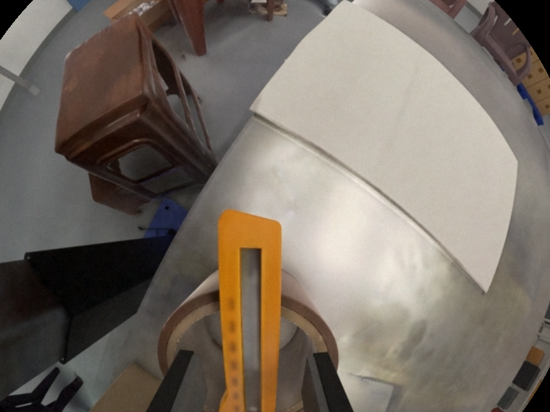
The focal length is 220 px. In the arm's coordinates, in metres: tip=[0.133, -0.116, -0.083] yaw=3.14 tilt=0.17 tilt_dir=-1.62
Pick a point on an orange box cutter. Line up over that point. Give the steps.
Orange box cutter: at (244, 383)
Spot straight below the gripper: (254, 367)
Offset right in the image ≈ -0.005 m
Offset up in the image ≈ -0.010 m
Image right, in the arm's axes = (cos(yaw), sin(yaw)) = (cos(3.14), sin(3.14)) = (-1.000, 0.002)
Image up, in the arm's axes = (-sin(yaw), cos(yaw)) = (-0.002, -1.000)
Move = offset right × image right + offset up × image up = -0.005 × (-1.000, 0.002) + (-0.010) × (-0.002, -1.000) = (0.005, 0.010) m
Target = tip + move = (0.133, -0.116) + (0.005, 0.010) = (0.138, -0.106) m
Distance to move = √(0.005² + 0.010²) = 0.011 m
Lined up already (within 0.02 m)? 0.011 < 0.02, so yes
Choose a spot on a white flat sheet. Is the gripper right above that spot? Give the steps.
White flat sheet: at (368, 81)
Spot straight below the gripper: (254, 367)
Offset right in the image ≈ 0.109 m
Offset up in the image ≈ 0.208 m
Image right, in the arm's axes = (cos(yaw), sin(yaw)) = (cos(3.14), sin(3.14)) = (-1.000, 0.002)
Image up, in the arm's axes = (-sin(yaw), cos(yaw)) = (-0.002, -1.000)
Move = offset right × image right + offset up × image up = 0.109 × (-1.000, 0.002) + 0.208 × (-0.002, -1.000) = (-0.109, -0.208) m
Target = tip + move = (0.133, -0.116) + (-0.109, -0.208) = (0.024, -0.324) m
Distance to move = √((-0.109)² + (-0.208)²) = 0.235 m
Lined up (within 0.02 m)? 0.235 ≥ 0.02, so no
